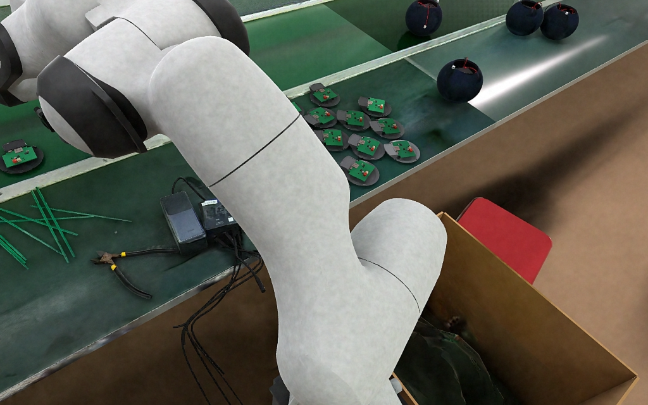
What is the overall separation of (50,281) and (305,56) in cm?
97.9

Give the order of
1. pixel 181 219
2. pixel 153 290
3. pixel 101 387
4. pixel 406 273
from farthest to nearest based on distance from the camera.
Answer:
pixel 101 387, pixel 181 219, pixel 153 290, pixel 406 273

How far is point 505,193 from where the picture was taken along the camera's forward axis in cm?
209.5

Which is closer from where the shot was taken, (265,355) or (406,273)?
(406,273)

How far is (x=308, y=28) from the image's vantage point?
1.488m

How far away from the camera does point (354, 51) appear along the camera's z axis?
1.421 m

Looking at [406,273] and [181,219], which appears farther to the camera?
[181,219]

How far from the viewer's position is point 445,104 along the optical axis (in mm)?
1270

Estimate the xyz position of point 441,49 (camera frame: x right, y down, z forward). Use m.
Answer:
(0.424, -0.554, 1.491)

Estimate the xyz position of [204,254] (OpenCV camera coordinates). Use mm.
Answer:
(-243, 104, 836)

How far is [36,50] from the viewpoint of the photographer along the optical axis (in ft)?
1.592

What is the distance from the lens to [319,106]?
3.915 feet

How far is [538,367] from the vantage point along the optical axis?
101.4 centimetres

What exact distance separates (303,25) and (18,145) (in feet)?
3.210

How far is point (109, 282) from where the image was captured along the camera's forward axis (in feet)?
2.542

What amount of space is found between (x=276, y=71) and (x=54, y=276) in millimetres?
838

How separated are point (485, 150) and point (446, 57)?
0.986 metres
